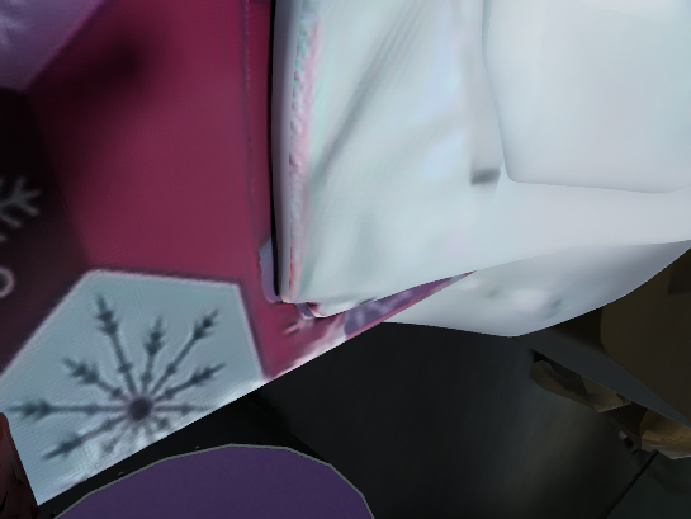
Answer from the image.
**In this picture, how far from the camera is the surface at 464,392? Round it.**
~153cm

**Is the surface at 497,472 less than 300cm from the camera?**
yes

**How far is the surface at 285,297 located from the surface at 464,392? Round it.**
~126cm

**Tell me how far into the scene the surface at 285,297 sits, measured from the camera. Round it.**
~31cm

